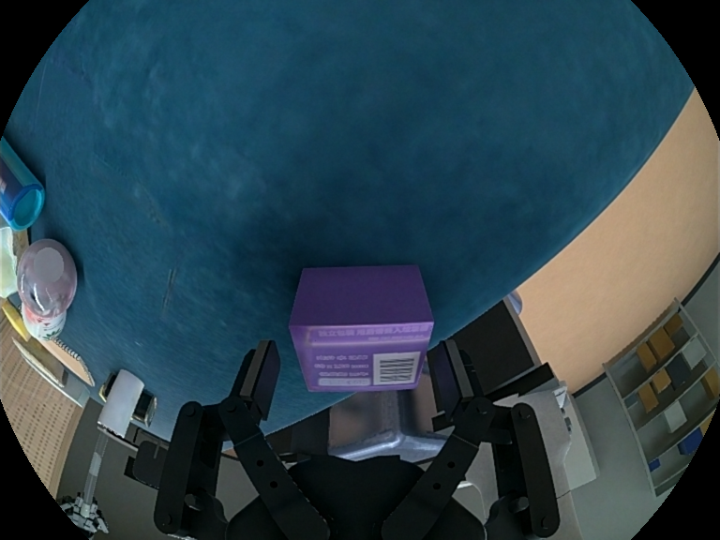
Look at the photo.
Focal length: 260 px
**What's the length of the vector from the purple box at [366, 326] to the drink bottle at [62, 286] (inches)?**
approximately 9.9 in

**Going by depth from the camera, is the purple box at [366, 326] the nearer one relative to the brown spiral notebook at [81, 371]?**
yes

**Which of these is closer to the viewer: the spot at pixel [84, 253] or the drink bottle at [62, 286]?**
the drink bottle at [62, 286]

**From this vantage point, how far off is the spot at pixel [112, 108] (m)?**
approximately 0.079 m

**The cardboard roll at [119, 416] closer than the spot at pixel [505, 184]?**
no

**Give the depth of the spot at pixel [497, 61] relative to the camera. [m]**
approximately 0.079 m

